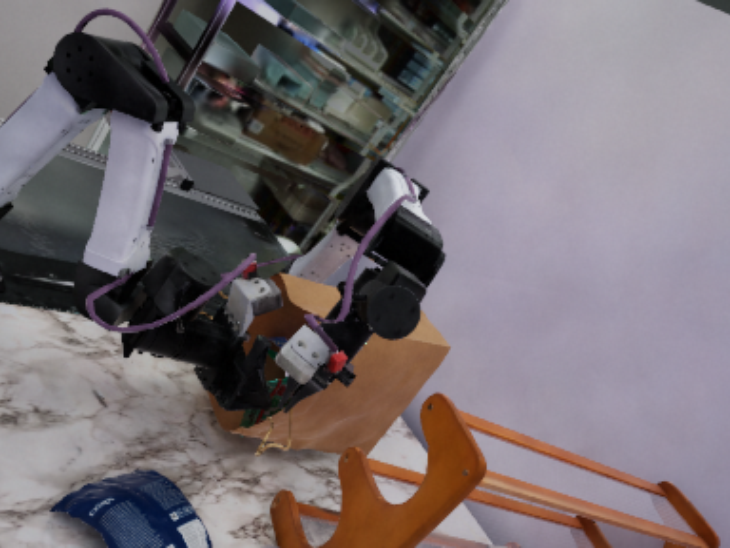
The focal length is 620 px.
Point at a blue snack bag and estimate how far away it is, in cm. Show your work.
Location: (145, 501)
Opposite edges: (53, 508), (193, 508)
Size in the image = 193 − 53 = 140 px
Actual size ≈ 14.4 cm
Depth = focal length × actual size ÷ size in the image = 620 × 14.4 ÷ 140 = 63.8 cm
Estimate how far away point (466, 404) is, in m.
1.220
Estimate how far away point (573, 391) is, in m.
1.086
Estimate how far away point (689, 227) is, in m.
1.014
